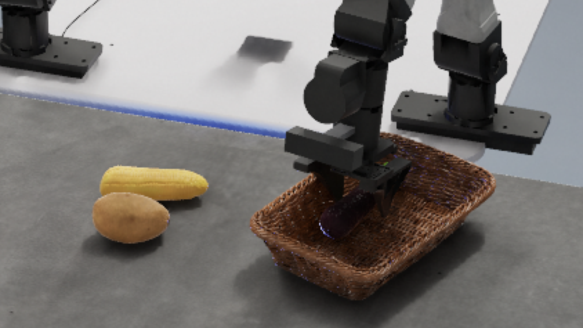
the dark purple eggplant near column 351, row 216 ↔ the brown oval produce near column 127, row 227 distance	27cm
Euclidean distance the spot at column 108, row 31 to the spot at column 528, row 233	73cm
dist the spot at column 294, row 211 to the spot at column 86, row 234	26cm
